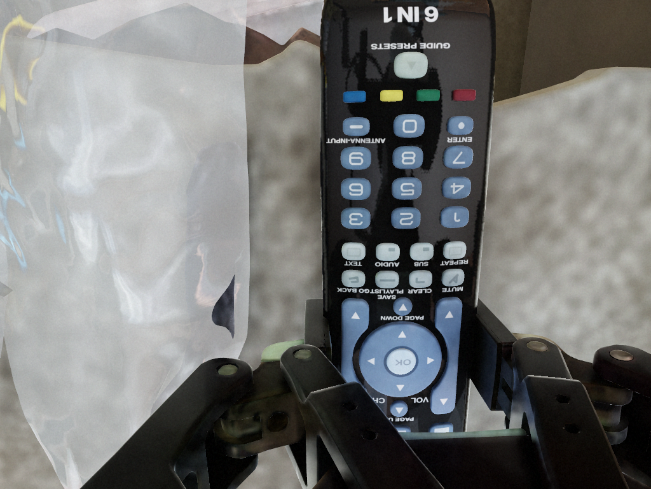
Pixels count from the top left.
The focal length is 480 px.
The spot at pixel (433, 109) has a depth from the camera of 0.13 m.
In camera coordinates, the spot at pixel (341, 210) has a depth of 0.14 m.
Looking through the camera, the spot at pixel (526, 317) is about 0.20 m away.
Between the spot at pixel (536, 6) and the spot at pixel (251, 207), the one that lies farther from the camera is the spot at pixel (536, 6).
Of the spot at pixel (199, 456) and the spot at pixel (311, 194), the one in front from the camera's view is the spot at pixel (199, 456).
